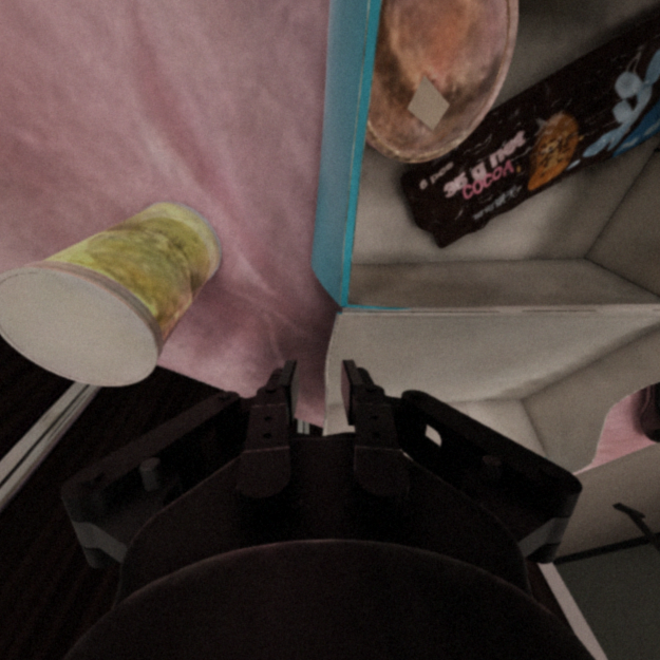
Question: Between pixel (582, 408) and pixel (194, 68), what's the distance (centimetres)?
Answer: approx. 47.2 cm

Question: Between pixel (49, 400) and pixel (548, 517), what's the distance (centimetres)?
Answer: approx. 69.6 cm

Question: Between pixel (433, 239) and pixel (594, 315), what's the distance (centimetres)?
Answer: approx. 14.3 cm

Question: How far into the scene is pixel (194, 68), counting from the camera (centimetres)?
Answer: approx. 19.9 cm

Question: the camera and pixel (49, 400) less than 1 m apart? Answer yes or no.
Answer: yes

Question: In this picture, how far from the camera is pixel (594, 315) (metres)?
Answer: approx. 0.220 m

